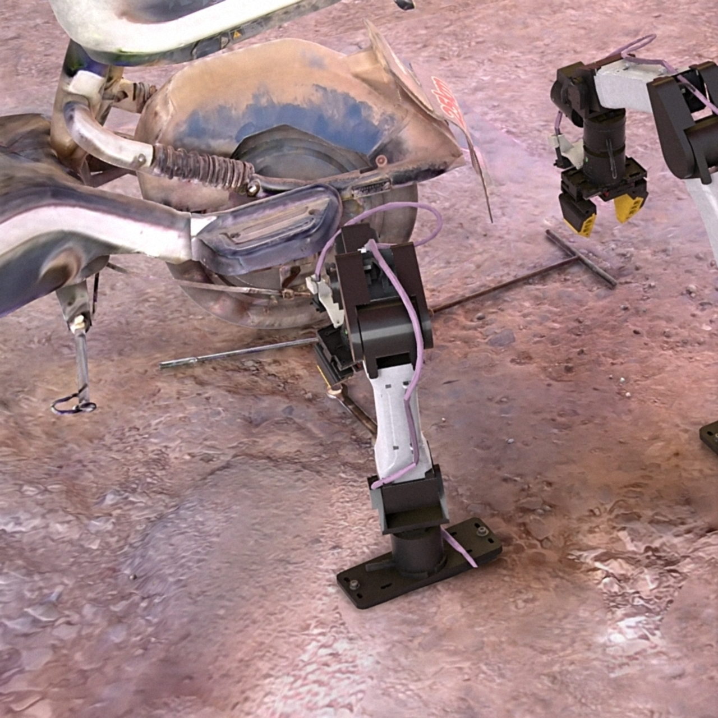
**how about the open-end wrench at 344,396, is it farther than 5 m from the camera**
no

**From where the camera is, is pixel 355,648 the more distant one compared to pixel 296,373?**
no

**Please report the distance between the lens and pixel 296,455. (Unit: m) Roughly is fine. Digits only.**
3.3

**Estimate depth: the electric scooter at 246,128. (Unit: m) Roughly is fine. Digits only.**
3.3

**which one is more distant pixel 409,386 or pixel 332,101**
pixel 332,101

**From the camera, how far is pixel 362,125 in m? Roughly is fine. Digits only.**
3.3

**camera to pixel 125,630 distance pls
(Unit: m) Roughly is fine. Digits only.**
3.0

